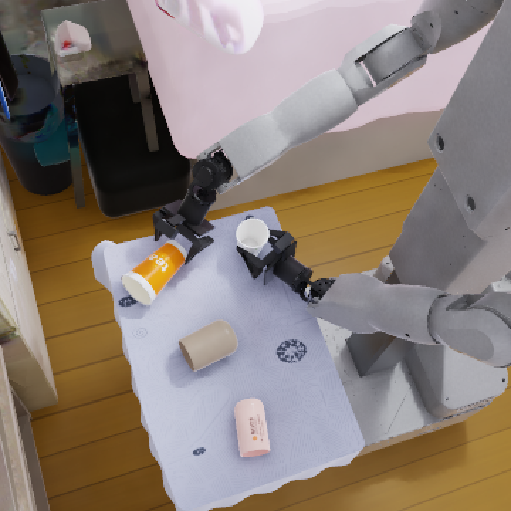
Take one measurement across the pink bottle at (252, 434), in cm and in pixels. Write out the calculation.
Actual size: about 11.9 cm
Edges: (247, 399), (255, 455)
Apparent size = sqrt((255 - 247)^2 + (455 - 399)^2) = 57 px
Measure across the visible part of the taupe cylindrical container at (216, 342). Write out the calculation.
Actual size: about 7.5 cm
Edges: (200, 328), (217, 360)
Apparent size = sqrt((217 - 200)^2 + (360 - 328)^2) = 36 px
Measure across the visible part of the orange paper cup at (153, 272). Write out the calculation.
Actual size: about 15.2 cm
Edges: (132, 295), (181, 245)
Apparent size = sqrt((181 - 132)^2 + (295 - 245)^2) = 70 px
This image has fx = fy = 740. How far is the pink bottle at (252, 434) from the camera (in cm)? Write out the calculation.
Distance from the camera = focal length * actual size / apparent size = 740 * 11.9 / 57 = 154.5 cm
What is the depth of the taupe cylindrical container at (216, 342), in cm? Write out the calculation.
Distance from the camera = focal length * actual size / apparent size = 740 * 7.5 / 36 = 154.2 cm
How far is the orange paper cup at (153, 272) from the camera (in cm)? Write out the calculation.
Distance from the camera = focal length * actual size / apparent size = 740 * 15.2 / 70 = 160.7 cm
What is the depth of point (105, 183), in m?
2.341
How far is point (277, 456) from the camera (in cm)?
150.9
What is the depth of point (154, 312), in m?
1.609
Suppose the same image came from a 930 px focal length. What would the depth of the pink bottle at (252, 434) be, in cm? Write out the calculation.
Distance from the camera = focal length * actual size / apparent size = 930 * 11.9 / 57 = 194.2 cm
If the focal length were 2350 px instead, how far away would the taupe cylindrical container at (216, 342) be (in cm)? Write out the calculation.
Distance from the camera = focal length * actual size / apparent size = 2350 * 7.5 / 36 = 489.6 cm
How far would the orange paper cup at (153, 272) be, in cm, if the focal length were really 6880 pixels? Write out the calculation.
Distance from the camera = focal length * actual size / apparent size = 6880 * 15.2 / 70 = 1493.9 cm
